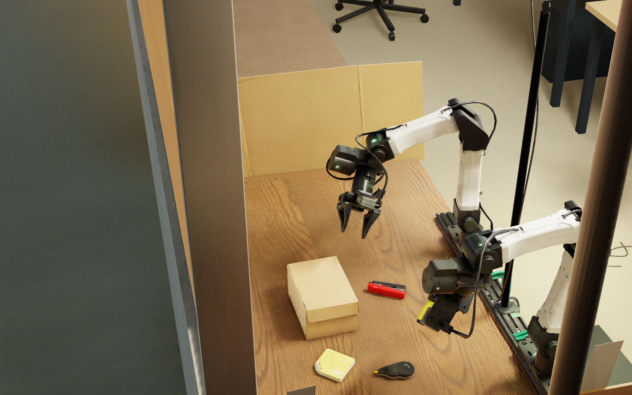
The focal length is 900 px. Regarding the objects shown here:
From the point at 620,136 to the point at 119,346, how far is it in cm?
264.5

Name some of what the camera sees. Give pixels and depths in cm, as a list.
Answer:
- black correction tape (407,371): 218.1 cm
- cardboard box (310,278): 234.4 cm

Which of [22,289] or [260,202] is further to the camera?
[22,289]

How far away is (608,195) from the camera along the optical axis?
106.5 centimetres

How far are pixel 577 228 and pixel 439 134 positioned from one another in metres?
0.541

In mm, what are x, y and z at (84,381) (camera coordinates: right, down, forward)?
(-824, 655, 3206)

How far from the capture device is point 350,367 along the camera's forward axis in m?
2.205

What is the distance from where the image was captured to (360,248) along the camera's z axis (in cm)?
261.9

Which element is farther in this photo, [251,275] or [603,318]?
[603,318]

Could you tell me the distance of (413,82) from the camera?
113.42 inches

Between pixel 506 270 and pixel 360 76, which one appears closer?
pixel 506 270

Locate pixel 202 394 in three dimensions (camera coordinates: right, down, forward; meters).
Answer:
(-0.206, 0.359, 1.641)

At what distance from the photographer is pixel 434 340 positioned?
2.292 metres

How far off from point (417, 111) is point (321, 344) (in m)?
0.978

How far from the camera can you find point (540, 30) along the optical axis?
192.5cm

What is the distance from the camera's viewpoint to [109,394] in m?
3.154

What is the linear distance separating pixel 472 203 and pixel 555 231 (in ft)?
1.844

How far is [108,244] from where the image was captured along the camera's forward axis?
388.6cm
